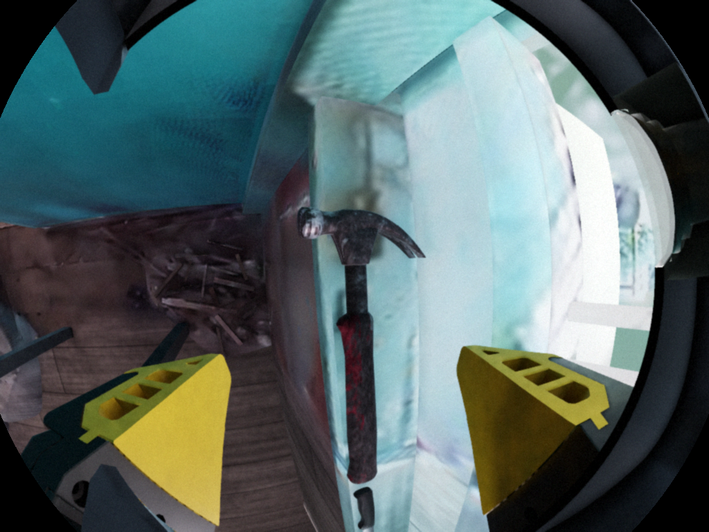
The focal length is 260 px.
From this vantage point, how far off is the black handled knife at (362, 503) in millimetres? Digits only.
Answer:
259
Checking: how far is the spot at (353, 461) from my camera right now in millimetres? Digits only.
Answer:
247
Work out how far the spot at (184, 158) is from the camera's viewpoint. Use millimetres. Digits only.
Answer:
425
Report the depth value at the spot at (249, 41). Use millimetres. Digits only.
Answer:
179
From the camera's point of view, how much farther is the spot at (249, 275) than the spot at (169, 121) in millimetres? Digits only.
Answer:
651
How far from the black handled knife at (362, 503) is the spot at (249, 41) in millimetres? Digits only.
Answer:
561
